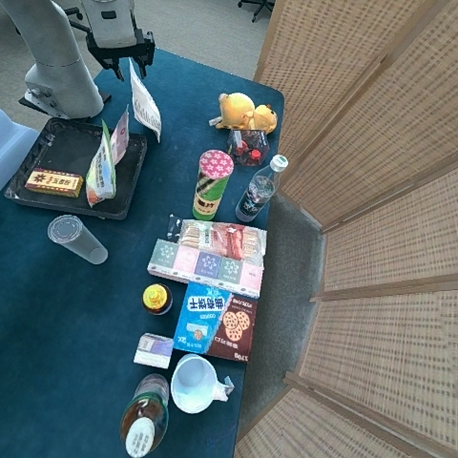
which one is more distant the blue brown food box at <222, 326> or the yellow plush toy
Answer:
the yellow plush toy
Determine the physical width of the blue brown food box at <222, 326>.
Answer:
161 millimetres
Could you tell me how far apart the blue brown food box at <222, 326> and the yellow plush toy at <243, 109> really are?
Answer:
631 millimetres
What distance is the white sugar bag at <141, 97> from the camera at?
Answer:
550 millimetres
